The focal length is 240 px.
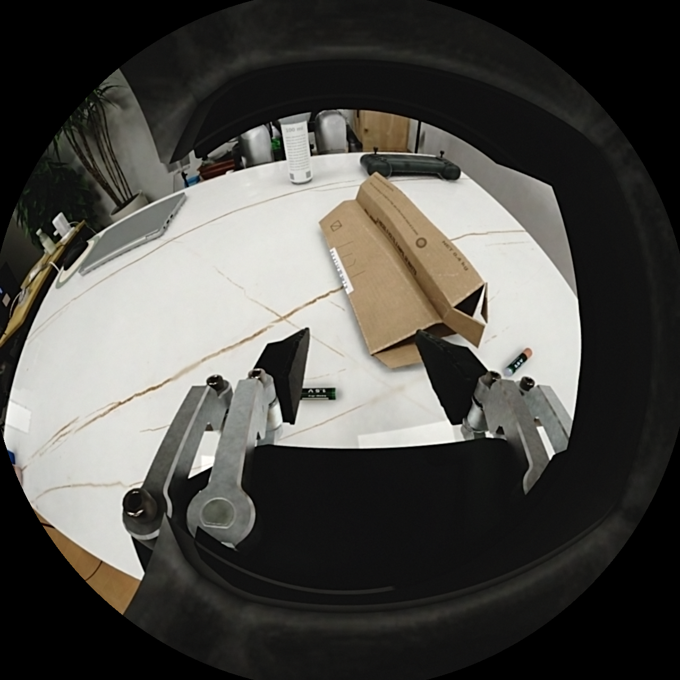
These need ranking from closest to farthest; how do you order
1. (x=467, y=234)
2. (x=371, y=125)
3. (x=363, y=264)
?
(x=363, y=264) < (x=467, y=234) < (x=371, y=125)

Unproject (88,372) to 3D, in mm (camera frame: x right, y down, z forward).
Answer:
(-361, 47, 210)

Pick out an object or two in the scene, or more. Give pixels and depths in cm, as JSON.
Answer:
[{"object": "silver laptop", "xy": [132, 237], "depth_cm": 34.1}, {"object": "dark gray remote controller", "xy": [394, 160], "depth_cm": 37.1}, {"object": "brown cardboard box", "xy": [423, 280], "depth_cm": 19.1}, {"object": "spray bottle", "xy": [303, 175], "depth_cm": 37.0}]

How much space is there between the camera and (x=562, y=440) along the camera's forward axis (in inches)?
1.34

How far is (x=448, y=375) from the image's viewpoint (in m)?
0.086

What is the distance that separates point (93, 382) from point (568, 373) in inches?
23.56

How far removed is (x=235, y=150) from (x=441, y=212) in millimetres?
615

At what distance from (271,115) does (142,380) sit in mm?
297

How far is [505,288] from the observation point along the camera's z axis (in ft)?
0.815

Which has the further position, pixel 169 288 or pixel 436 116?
pixel 169 288

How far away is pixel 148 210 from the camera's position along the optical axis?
40.1 centimetres

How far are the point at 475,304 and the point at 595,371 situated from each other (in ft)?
0.642

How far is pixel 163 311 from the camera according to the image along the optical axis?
25.2cm

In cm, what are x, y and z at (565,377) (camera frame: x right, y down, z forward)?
(25.5, 4.3, 18.6)

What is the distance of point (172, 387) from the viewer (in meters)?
0.202

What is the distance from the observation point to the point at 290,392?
78 millimetres

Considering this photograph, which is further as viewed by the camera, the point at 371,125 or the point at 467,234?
the point at 371,125

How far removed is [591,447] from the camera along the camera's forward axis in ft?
0.028
